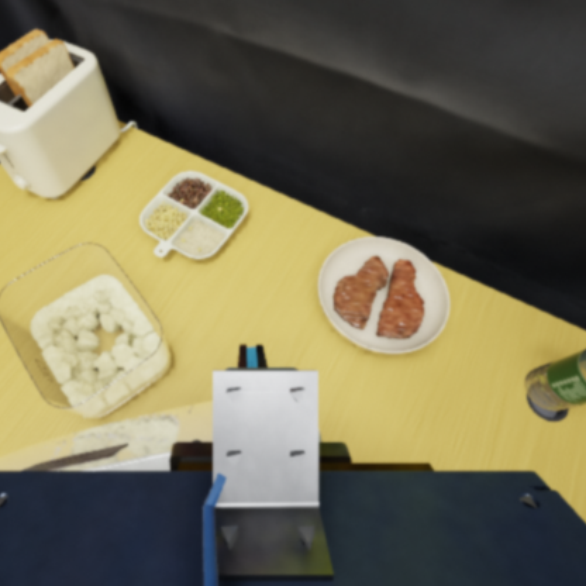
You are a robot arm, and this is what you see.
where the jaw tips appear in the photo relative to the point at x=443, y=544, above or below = Above.
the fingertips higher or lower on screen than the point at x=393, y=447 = Higher.
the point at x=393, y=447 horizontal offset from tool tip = Right 21.4 cm.
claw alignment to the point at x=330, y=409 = Right 13.0 cm / down 25.9 cm.
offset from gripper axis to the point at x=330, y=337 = Right 14.1 cm / down 18.4 cm.
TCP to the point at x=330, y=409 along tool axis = 28.9 cm.
